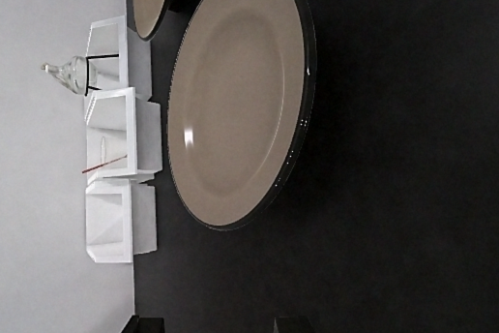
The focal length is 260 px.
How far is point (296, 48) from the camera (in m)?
0.166
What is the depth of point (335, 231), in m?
0.199
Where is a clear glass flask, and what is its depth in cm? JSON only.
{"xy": [77, 67], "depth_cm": 56.7}
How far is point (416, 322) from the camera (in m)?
0.154
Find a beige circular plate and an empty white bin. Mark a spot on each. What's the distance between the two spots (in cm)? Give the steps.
Beige circular plate: pixel (239, 46), depth ≈ 25.2 cm
Empty white bin: pixel (117, 224), depth ≈ 70.8 cm
Offset in the image plane ≈ 36.6 cm
Depth offset = 70.8 - 25.2 = 45.6 cm
Total distance = √(offset in the image plane² + depth offset²) = √(36.6² + 45.6²) = 58.5 cm
